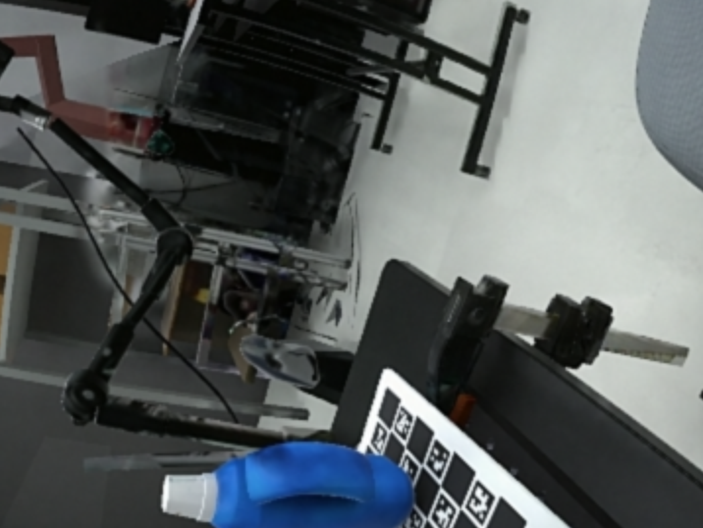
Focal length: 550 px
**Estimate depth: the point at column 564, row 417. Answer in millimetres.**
Estimated at 263 millimetres.

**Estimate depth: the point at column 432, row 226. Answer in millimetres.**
Estimated at 1898 millimetres.

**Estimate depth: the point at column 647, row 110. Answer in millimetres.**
Estimated at 506 millimetres.

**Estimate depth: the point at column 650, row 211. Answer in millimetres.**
Estimated at 1080 millimetres.

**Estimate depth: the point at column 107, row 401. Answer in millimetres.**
Estimated at 425 millimetres.

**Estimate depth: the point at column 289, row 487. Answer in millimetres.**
Estimated at 228 millimetres.

